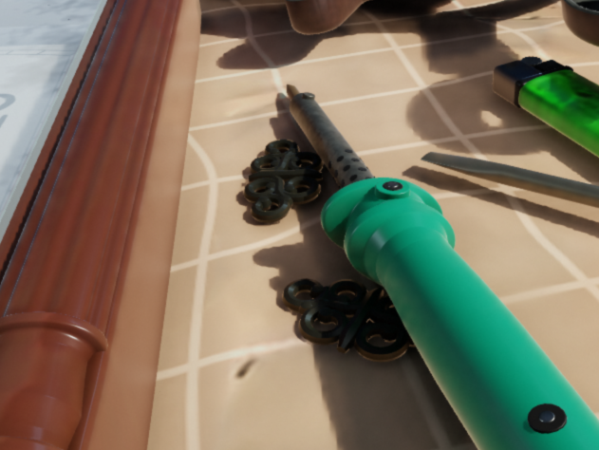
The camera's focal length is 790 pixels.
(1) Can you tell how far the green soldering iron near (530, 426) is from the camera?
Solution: 129mm
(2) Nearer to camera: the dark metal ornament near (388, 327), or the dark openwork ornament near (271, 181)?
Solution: the dark metal ornament
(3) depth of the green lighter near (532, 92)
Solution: 264mm
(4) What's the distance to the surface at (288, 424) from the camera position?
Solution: 168mm
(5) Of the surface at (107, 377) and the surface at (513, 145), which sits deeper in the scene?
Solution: the surface at (513, 145)
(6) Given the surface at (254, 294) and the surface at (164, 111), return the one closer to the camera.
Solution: the surface at (254, 294)
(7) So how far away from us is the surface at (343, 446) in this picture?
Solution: 162mm
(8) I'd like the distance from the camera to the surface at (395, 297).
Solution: 177mm
